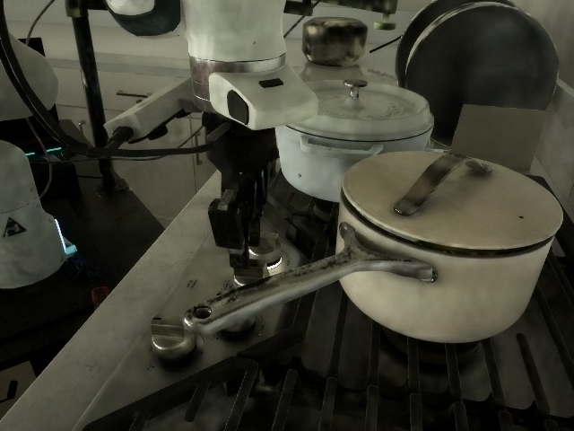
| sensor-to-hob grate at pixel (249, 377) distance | 0.397 m |
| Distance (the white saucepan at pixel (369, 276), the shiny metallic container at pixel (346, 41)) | 1.438 m |
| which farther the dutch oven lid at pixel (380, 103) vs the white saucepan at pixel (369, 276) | the dutch oven lid |
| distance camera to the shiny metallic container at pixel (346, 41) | 1.675 m |
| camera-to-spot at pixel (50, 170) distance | 1.068 m |
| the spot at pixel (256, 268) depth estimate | 0.526 m |
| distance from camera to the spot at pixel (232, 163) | 0.438 m |
